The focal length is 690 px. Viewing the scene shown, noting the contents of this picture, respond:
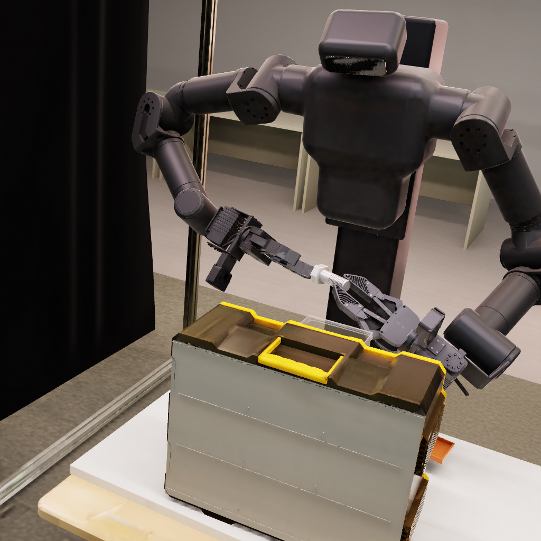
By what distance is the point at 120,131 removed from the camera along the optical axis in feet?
8.412

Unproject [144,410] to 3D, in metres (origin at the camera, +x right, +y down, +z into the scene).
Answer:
(-0.258, 0.288, 1.423)

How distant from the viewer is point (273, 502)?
1.086 m

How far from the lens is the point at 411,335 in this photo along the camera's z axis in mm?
1246

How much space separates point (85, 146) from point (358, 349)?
165.2 cm

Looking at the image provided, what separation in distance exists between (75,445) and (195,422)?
1301mm

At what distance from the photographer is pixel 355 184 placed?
1.430 metres

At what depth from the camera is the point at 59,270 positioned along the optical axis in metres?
2.448

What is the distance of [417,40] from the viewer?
1.453 m

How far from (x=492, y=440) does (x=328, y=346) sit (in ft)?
5.746

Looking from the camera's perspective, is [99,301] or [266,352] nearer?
[266,352]

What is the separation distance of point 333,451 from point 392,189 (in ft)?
1.987

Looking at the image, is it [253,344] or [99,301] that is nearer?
[253,344]

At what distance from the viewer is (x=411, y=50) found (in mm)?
1465

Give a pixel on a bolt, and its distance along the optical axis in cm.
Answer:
(332,279), 131.6 cm

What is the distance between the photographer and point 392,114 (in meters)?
1.323

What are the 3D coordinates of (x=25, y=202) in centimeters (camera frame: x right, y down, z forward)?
(-78.9, -22.0, 223.1)

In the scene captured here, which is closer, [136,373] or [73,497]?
[73,497]
